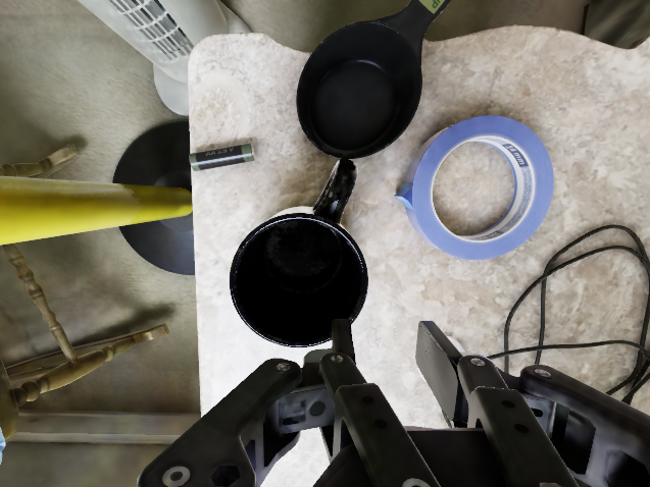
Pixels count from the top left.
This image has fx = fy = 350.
Going straight from the battery near (213, 157) to the surface at (369, 316) covers 0.187 metres.
Along the camera's viewing axis, the blue tape roll near (530, 192) is 0.278 metres out.
Measured from the camera, the black mug near (270, 292) is 0.275 metres away.
The distance between the camera and the black measuring cup near (344, 113) comes out to 0.281 metres.
The actual distance between the black measuring cup near (344, 113) and the black cable near (646, 261) is close to 0.284 metres.
